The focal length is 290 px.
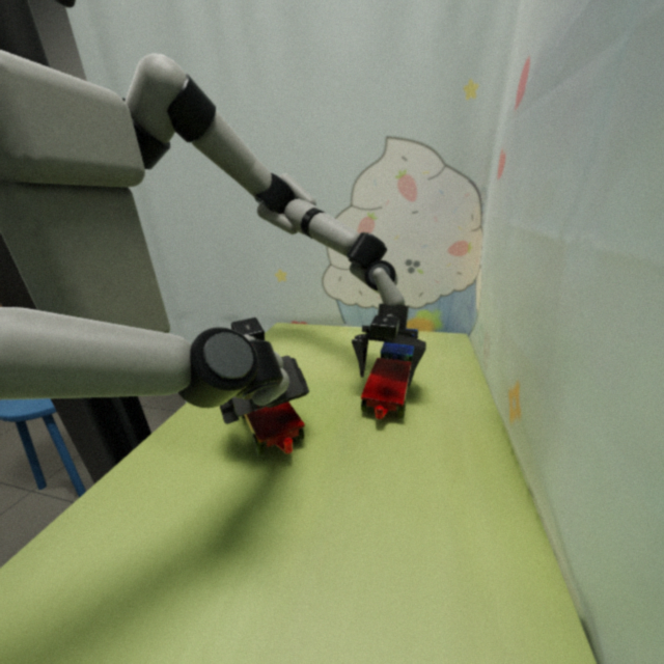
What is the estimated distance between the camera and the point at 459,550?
32.6 cm

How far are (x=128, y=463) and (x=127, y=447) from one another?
259 mm

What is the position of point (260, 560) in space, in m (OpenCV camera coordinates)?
(-0.079, 0.255, 0.325)

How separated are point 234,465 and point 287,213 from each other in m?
0.528

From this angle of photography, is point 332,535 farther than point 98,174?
No

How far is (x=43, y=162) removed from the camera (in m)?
0.355

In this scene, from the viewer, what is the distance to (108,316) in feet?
1.553

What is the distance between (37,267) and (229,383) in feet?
1.254

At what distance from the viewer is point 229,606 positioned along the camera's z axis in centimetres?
28.9

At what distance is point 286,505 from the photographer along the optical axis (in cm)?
38.3

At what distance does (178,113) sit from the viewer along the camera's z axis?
0.503 m

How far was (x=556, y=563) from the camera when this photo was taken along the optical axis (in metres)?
0.310

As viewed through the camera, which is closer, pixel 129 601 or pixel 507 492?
pixel 129 601

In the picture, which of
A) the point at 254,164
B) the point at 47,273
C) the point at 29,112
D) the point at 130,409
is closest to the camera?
the point at 29,112

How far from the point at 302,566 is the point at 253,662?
0.080 metres

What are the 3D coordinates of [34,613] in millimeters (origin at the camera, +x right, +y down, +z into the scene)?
(-296, 281, 290)

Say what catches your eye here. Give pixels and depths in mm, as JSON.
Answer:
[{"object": "red toy carriage", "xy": [386, 385], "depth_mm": 549}]

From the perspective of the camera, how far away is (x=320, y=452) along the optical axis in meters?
0.463
